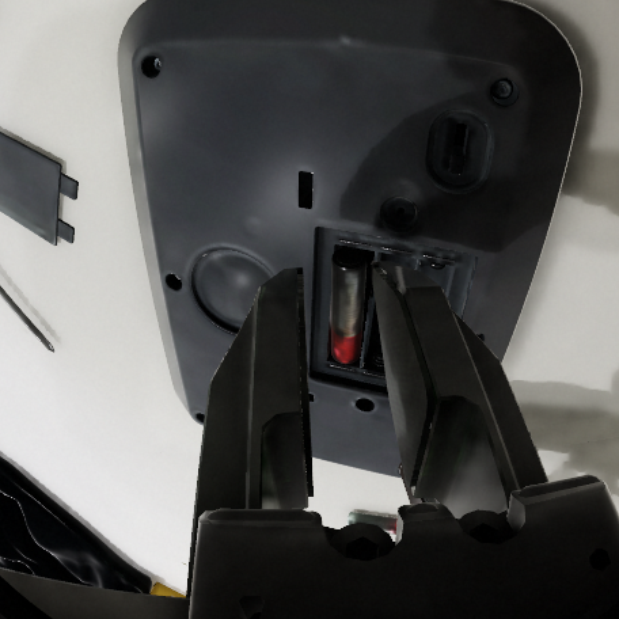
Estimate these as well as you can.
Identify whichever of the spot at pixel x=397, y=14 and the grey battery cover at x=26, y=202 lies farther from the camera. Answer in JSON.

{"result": "grey battery cover at x=26, y=202"}

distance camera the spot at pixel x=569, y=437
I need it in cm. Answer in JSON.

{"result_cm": 17.0}

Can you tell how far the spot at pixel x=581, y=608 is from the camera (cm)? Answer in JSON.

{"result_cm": 2.3}

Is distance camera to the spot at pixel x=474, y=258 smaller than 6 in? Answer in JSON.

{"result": true}

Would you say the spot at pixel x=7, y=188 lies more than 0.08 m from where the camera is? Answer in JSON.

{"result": true}

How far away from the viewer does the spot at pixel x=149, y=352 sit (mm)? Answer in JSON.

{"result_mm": 216}

